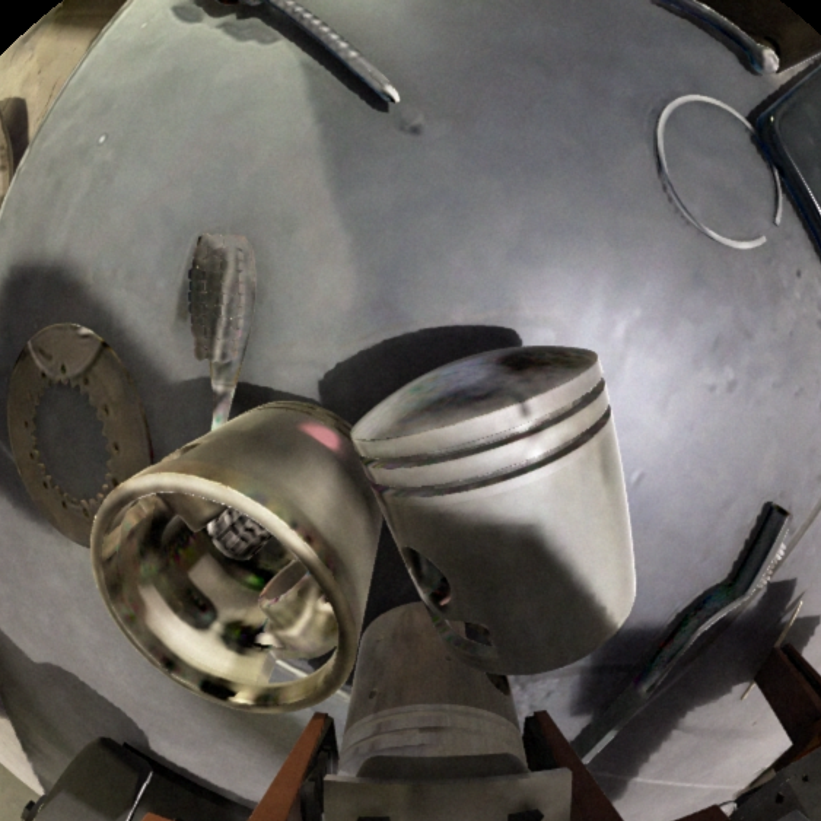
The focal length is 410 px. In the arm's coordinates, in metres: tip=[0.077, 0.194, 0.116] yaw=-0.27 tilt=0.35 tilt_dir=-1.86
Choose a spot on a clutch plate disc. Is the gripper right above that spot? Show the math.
Clutch plate disc: at (111, 394)
Where the gripper would land: (429, 652)
Offset right in the image ~ -0.114 m
Offset up in the image ~ 0.107 m
Image right, in the arm's axes = (cos(yaw), sin(yaw)) = (cos(-0.27), sin(-0.27)) = (0.964, -0.267)
Image up, in the arm's axes = (-sin(yaw), cos(yaw)) = (0.267, 0.964)
Move = offset right * image right + offset up * image up = -0.114 * (0.964, -0.267) + 0.107 * (0.267, 0.964) = (-0.081, 0.134) m
Goal = tip + move = (0.077, 0.194) + (-0.081, 0.134) = (-0.004, 0.328) m
Length of the move = sqrt((-0.081)**2 + 0.134**2) = 0.157 m
Lined up (within 0.02 m)? 0.157 >= 0.02, so no
